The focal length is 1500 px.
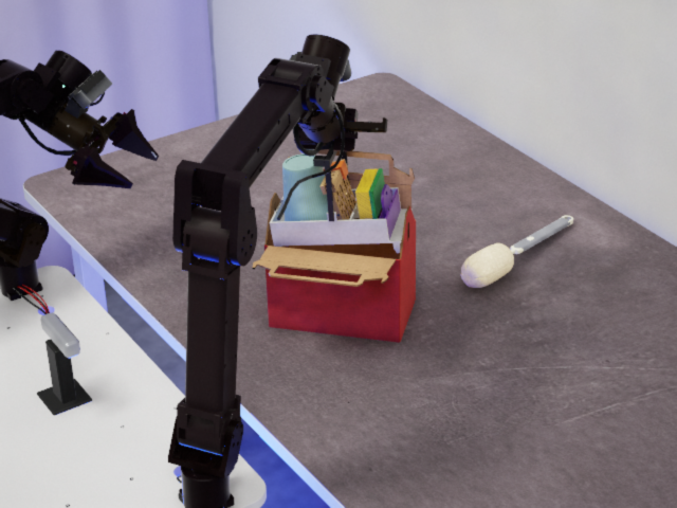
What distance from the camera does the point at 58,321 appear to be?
82.00 inches

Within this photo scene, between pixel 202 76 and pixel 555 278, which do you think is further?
pixel 202 76

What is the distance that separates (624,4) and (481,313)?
1.788 ft

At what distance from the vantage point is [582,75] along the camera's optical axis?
8.252 ft

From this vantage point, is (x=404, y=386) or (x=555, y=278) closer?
(x=404, y=386)

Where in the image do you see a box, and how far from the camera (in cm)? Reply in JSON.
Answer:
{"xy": [340, 306], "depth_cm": 221.4}

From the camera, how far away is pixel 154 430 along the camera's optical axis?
2.065 m

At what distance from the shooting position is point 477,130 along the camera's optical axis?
9.155 feet

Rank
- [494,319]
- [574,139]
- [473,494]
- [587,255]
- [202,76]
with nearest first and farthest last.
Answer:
[473,494]
[494,319]
[587,255]
[574,139]
[202,76]

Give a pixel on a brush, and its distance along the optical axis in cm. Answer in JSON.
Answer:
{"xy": [489, 268], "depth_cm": 230.5}

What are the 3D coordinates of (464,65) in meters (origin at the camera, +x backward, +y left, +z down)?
(-2.801, -0.236, -0.353)

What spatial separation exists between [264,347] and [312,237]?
0.605 ft

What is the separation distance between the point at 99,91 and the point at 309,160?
336mm

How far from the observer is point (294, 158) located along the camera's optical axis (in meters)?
2.189

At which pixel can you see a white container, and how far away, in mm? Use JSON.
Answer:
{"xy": [318, 235], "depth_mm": 2169}

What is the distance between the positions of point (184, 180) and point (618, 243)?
0.944m

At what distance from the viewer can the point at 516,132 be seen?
2727 millimetres

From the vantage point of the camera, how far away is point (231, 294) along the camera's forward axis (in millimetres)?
1808

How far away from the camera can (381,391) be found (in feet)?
6.980

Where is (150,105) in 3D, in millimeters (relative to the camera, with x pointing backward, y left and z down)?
(-3662, 458, -363)
